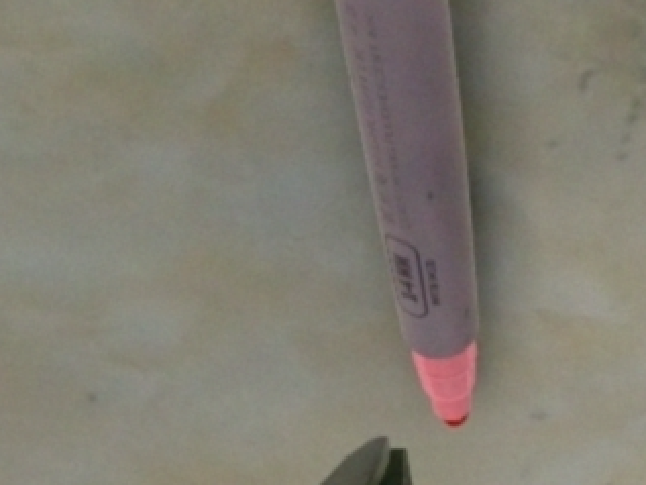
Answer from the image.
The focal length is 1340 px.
Question: Tell me the distance from the viewpoint to the surface at x=302, y=137. Use centimetres. Roughly is fine. Spell it out.
Answer: seventeen centimetres

Question: Which is more close to camera, the surface at x=115, y=314 or the surface at x=400, y=45?
Answer: the surface at x=400, y=45

Question: Out of the surface at x=530, y=406 and the surface at x=431, y=261, which one is the farther away?
Answer: the surface at x=530, y=406

